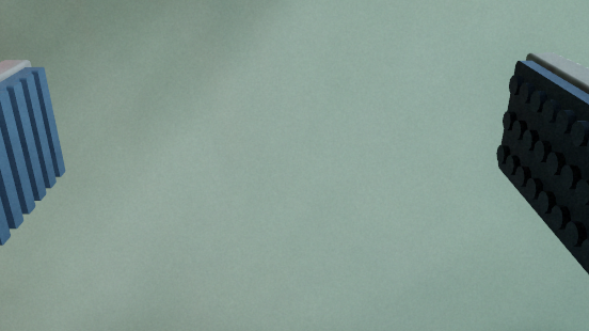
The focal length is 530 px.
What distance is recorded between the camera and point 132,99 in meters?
0.217

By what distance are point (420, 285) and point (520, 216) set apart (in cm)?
4.7

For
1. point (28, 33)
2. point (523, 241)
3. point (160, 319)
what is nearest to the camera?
point (523, 241)

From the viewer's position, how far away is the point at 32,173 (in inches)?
3.16

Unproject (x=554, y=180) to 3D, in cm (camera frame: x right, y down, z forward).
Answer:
(3.6, 0.2, 7.5)

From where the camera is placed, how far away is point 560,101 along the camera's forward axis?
0.073m

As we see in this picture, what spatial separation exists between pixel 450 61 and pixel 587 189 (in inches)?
5.03

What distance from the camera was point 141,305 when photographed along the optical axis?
0.821ft

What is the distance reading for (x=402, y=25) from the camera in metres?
0.185

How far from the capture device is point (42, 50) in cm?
22.0

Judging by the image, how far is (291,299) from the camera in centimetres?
23.0

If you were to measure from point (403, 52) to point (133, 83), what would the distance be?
0.356 feet

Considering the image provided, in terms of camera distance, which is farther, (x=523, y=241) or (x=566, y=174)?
(x=523, y=241)

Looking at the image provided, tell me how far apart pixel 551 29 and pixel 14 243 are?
25.1 centimetres

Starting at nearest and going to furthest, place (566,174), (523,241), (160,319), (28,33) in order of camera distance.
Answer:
(566,174)
(523,241)
(28,33)
(160,319)

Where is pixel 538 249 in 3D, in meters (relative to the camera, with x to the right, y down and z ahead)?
(0.089, 0.031, 0.198)

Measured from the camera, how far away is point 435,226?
0.205 metres

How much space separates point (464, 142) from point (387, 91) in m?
0.033

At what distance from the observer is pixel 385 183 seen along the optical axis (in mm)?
204

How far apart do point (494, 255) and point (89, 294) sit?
187 millimetres

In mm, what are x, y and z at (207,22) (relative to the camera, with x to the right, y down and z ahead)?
(-33, -54, 200)

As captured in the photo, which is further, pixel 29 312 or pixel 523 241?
pixel 29 312

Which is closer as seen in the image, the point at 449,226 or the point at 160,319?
the point at 449,226
